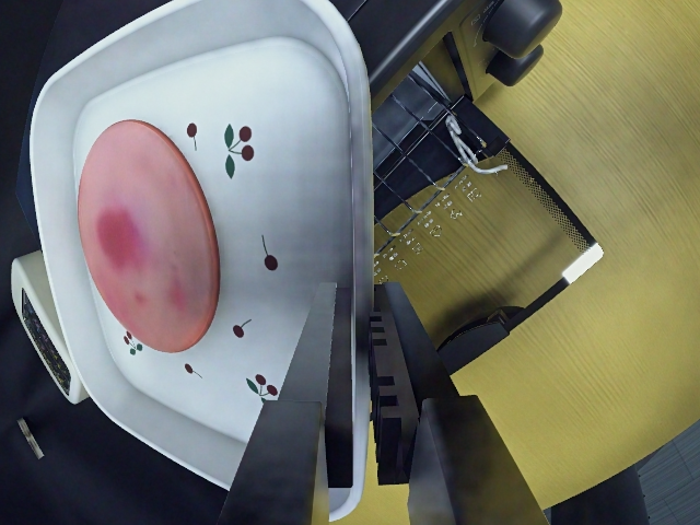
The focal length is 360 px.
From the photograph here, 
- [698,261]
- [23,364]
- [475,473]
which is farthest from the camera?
[23,364]

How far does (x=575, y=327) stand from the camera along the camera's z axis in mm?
267

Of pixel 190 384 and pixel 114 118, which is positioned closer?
pixel 114 118

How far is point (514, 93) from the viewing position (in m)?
0.239

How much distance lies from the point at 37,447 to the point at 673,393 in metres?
1.165

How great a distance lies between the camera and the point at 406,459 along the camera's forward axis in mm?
34

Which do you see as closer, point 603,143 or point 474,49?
point 474,49

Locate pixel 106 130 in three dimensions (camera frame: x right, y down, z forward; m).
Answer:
(-0.085, -0.046, 0.100)

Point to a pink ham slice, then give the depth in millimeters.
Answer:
[151,248], 104 millimeters

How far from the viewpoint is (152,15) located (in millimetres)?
63

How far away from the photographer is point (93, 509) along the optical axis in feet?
2.007

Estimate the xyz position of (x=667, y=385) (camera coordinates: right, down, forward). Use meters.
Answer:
(0.308, 0.119, 0.238)

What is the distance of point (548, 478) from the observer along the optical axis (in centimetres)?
31.3

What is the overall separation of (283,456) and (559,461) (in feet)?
1.352

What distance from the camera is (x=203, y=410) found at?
124mm

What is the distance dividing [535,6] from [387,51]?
6.5 cm

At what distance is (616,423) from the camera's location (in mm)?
268

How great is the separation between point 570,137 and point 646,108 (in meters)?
0.075
